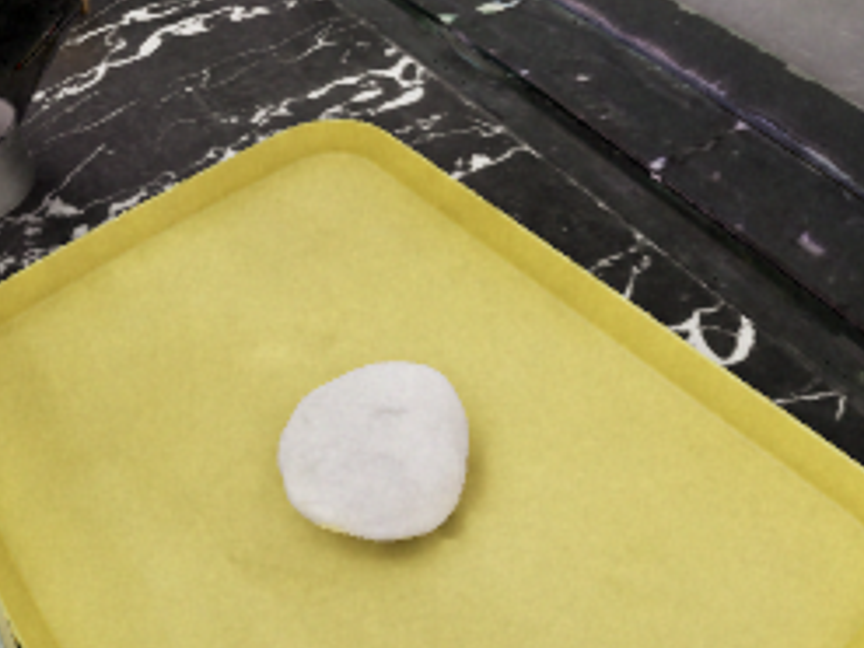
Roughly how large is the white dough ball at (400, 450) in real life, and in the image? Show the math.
True span: about 5.6 cm
Edge pixels: (279, 450), (467, 450)
Span in the image = 467 - 279 = 188 px
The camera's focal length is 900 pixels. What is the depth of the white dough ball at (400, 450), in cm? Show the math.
Distance = focal length * true span / span in the image = 900 * 5.6 / 188 = 26.8 cm
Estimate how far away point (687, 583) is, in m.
0.246
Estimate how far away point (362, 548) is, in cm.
25.1
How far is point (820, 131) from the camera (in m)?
0.414
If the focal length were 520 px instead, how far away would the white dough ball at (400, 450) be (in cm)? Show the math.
Distance = focal length * true span / span in the image = 520 * 5.6 / 188 = 15.5 cm
